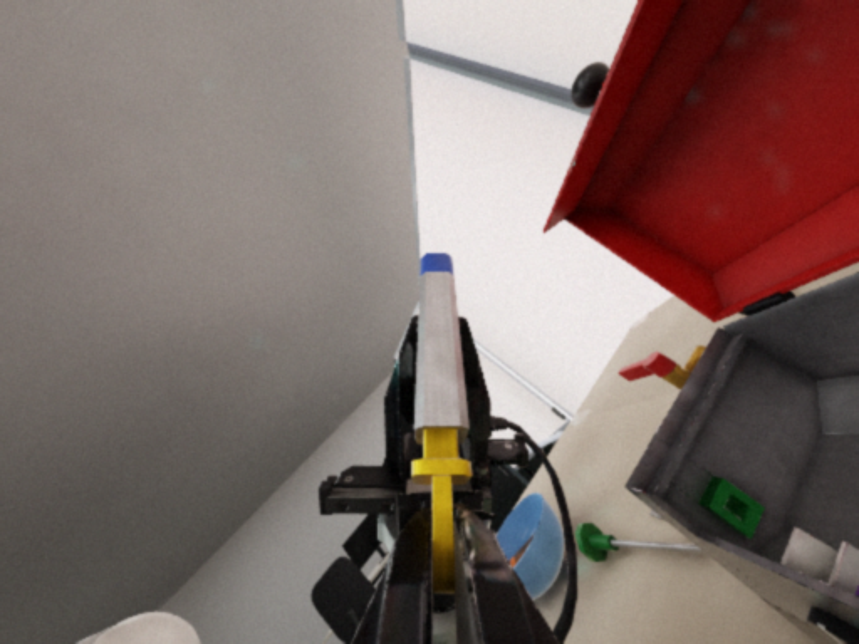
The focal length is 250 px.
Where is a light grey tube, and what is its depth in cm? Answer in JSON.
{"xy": [433, 342], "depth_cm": 9.4}
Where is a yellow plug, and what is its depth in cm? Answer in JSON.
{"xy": [442, 450], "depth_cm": 7.3}
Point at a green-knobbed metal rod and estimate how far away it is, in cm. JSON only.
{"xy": [593, 549], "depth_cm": 27.1}
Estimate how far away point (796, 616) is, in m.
0.11
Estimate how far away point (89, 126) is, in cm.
101.3
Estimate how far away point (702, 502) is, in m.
0.14
